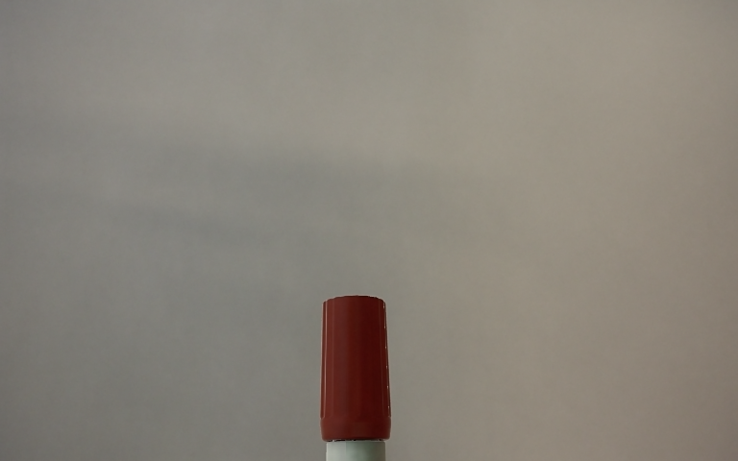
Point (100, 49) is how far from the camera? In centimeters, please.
35 centimeters.

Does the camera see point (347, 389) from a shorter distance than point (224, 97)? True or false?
True.

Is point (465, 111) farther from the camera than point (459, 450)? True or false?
True.

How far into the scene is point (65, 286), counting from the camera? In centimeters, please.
29 centimeters.

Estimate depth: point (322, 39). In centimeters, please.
36 centimeters.

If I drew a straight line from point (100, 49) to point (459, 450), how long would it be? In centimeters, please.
26 centimeters.

